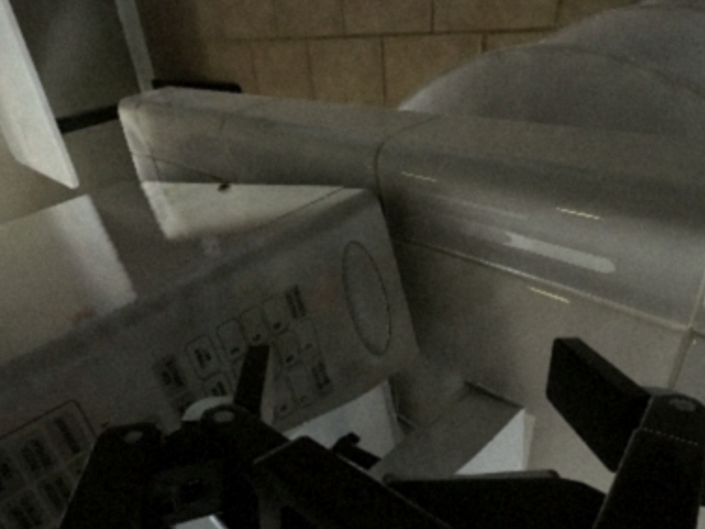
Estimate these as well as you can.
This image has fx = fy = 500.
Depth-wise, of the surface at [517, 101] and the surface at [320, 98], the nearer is the surface at [517, 101].
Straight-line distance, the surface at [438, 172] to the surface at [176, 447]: 7 inches.
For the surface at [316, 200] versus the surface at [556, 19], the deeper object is the surface at [556, 19].
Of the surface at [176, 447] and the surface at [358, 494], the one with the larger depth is the surface at [176, 447].
